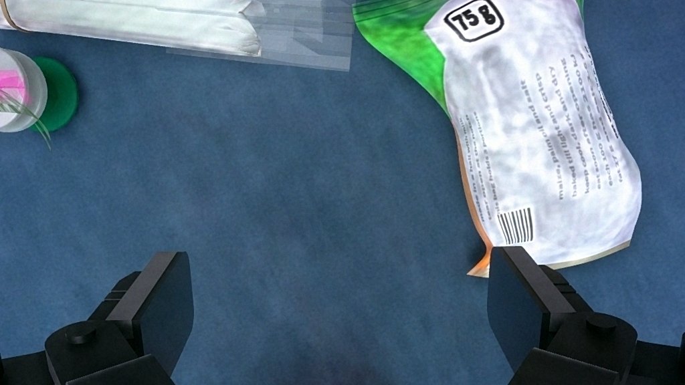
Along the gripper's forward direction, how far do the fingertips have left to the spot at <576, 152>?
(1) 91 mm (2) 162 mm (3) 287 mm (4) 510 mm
1
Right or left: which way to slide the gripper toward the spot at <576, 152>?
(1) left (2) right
2
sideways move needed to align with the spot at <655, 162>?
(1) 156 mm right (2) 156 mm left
1
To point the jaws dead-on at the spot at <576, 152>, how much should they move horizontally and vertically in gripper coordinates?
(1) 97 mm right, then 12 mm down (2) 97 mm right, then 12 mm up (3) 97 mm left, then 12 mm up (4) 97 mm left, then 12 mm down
2
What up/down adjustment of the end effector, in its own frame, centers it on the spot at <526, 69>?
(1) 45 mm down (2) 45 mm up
2
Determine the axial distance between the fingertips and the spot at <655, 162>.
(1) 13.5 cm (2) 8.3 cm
1
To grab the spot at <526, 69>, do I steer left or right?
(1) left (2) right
2
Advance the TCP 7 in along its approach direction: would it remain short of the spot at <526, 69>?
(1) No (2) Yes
1
